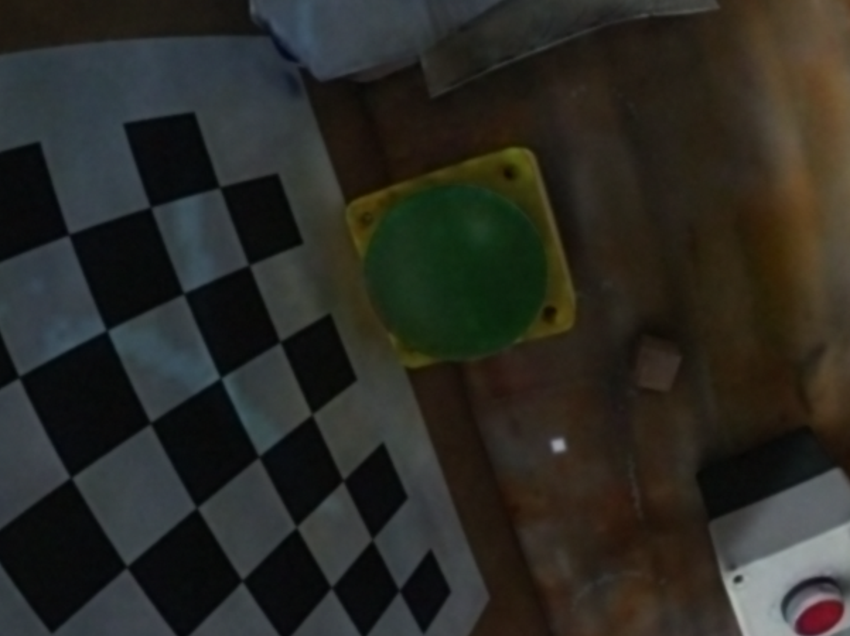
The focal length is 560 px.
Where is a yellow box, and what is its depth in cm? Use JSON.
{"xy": [485, 263], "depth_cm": 16.9}
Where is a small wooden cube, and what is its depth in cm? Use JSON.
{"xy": [644, 362], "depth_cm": 25.1}
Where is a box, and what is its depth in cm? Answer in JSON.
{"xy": [768, 563], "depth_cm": 21.1}
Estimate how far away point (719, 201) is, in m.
0.23
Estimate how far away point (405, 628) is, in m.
0.23
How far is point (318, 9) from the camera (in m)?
0.14
